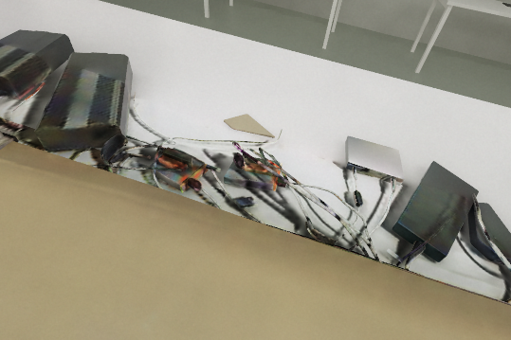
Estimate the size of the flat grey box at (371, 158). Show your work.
Actual size ≈ 12.6 cm
Edge pixels: (345, 151), (402, 168)
Size in pixels = √((402 − 345)² + (168 − 151)²) = 59 px
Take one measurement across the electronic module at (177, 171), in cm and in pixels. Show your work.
Actual size ≈ 6.0 cm
Edge pixels: (170, 184), (189, 154)
Size in pixels = √((189 − 170)² + (184 − 154)²) = 36 px
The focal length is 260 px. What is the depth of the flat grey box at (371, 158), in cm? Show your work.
Distance from the camera = focal length × actual size / size in pixels = 260 × 12.6 / 59 = 55.5 cm
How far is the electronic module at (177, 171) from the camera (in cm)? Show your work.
Distance from the camera = focal length × actual size / size in pixels = 260 × 6.0 / 36 = 43.3 cm
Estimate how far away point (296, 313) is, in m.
0.33
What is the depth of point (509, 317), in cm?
35.8
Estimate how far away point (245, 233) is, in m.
0.39
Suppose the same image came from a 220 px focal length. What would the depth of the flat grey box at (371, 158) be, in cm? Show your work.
Distance from the camera = focal length × actual size / size in pixels = 220 × 12.6 / 59 = 47.0 cm
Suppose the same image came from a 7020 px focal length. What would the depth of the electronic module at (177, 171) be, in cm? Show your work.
Distance from the camera = focal length × actual size / size in pixels = 7020 × 6.0 / 36 = 1170.0 cm
